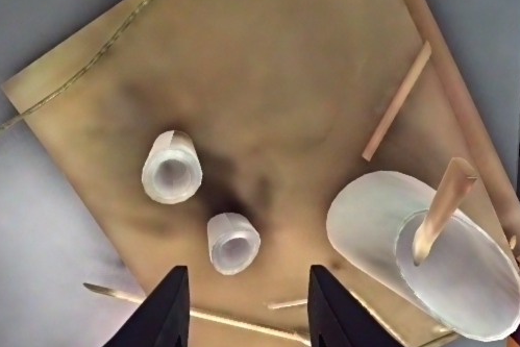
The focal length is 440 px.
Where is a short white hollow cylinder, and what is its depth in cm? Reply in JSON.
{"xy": [164, 167], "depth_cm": 12.5}
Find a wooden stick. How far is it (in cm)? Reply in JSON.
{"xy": [426, 236], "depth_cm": 11.0}
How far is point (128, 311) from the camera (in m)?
0.18
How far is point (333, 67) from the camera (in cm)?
14.5
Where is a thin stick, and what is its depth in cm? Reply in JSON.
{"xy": [388, 116], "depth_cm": 14.7}
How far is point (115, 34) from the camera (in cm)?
13.8
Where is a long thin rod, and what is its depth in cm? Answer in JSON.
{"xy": [225, 318], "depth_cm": 16.5}
